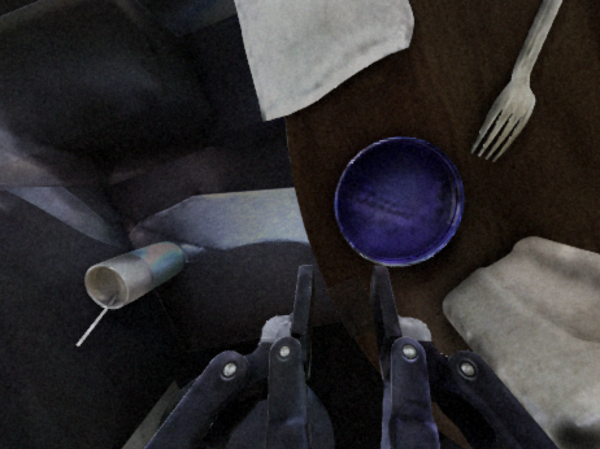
depth reading for the fork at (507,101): 0.172 meters
end effector to the purple jar lid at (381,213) axial: 0.072 meters
fingertips to the spot at (407,290) along approach axis: 0.042 meters
sideways move to the fork: Right by 0.111 meters
